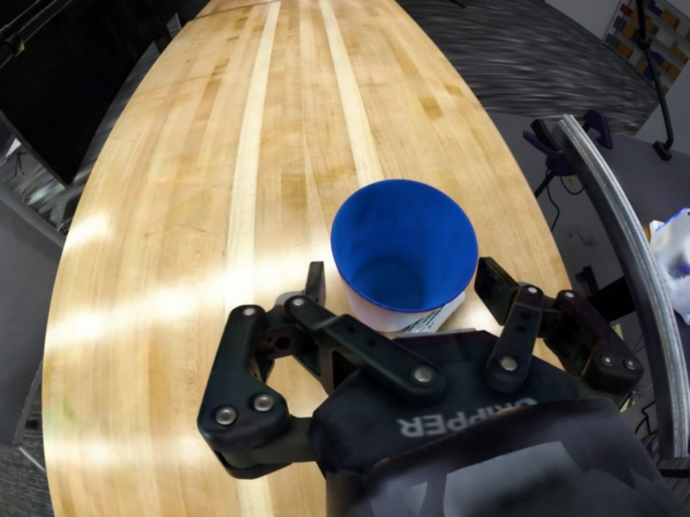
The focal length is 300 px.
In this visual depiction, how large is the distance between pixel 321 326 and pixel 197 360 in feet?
0.60

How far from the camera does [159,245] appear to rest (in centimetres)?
26.5

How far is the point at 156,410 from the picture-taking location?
197 millimetres

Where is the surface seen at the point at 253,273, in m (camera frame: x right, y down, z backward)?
(-0.080, 0.013, -0.252)

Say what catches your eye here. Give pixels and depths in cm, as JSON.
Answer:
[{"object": "blue cup", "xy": [385, 237], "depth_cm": 22.4}]

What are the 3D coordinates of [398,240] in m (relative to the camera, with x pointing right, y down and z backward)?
(0.041, -0.014, -0.226)

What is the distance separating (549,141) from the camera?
0.51 meters

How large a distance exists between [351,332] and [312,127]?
1.009ft

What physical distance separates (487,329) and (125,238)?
0.38 metres

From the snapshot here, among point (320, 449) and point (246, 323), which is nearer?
point (320, 449)

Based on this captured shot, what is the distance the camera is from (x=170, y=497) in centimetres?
16.3

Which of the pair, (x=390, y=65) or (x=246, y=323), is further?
(x=390, y=65)

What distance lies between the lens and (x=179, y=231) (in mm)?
272

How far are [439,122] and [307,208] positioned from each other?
20.8 cm

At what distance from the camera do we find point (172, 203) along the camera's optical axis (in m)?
0.29

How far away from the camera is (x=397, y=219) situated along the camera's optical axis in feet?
0.67

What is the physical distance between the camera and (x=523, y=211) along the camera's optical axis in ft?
0.92
